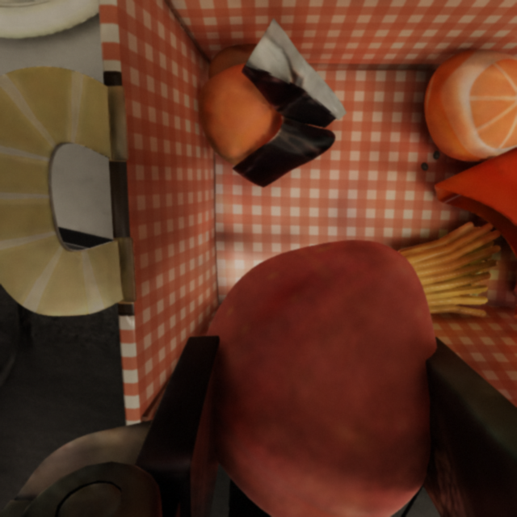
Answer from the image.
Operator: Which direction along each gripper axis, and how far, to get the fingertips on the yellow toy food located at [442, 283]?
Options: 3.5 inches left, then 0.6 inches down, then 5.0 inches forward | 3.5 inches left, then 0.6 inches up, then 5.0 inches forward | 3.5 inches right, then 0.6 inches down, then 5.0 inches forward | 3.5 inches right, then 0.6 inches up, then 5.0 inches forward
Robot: 3.5 inches right, then 0.6 inches down, then 5.0 inches forward
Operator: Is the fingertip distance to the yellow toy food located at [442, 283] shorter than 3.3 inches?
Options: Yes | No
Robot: No
